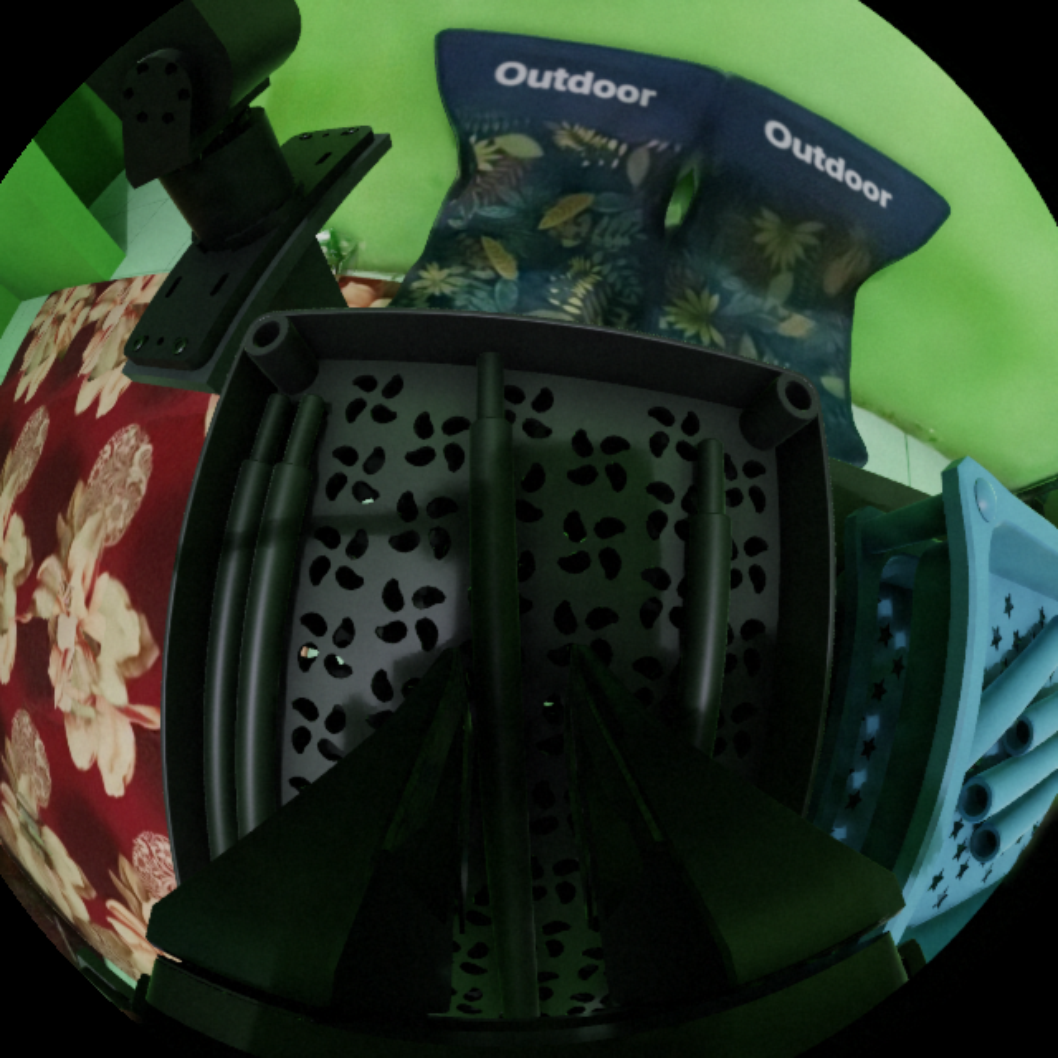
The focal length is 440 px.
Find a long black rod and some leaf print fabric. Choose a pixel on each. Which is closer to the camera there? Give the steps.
Long black rod: at (488, 483), depth ~ 10.6 cm
Leaf print fabric: at (587, 167), depth ~ 43.3 cm
Depths: 10.6 < 43.3
Closer to the camera: long black rod
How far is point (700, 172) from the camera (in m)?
0.393
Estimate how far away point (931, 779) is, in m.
0.062
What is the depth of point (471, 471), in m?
0.109
